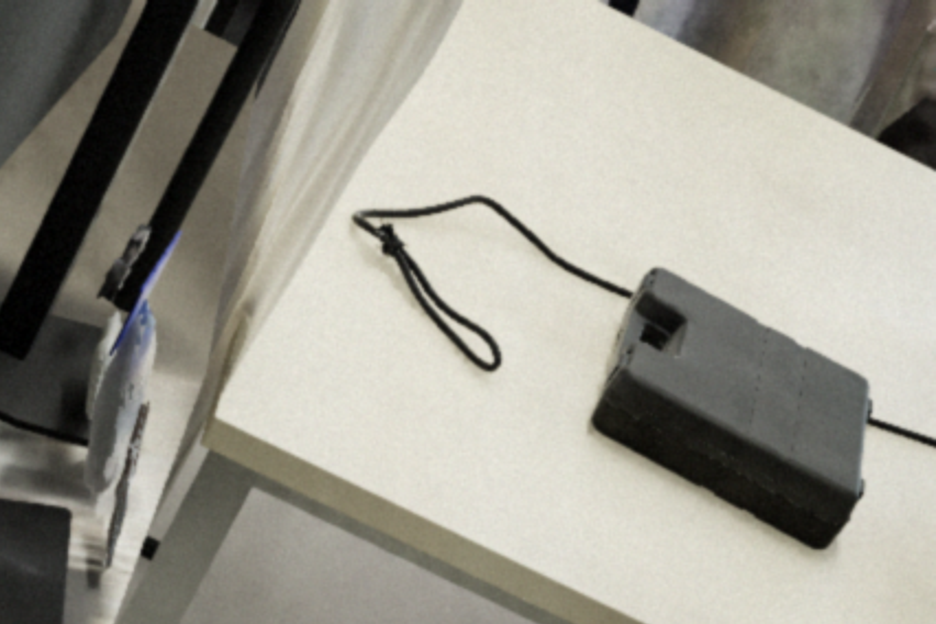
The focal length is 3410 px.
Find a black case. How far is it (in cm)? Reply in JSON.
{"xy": [669, 409], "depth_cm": 264.8}
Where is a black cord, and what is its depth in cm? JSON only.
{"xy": [405, 262], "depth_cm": 273.5}
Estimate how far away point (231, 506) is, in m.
2.477
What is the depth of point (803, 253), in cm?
326.1
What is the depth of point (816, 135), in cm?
360.0
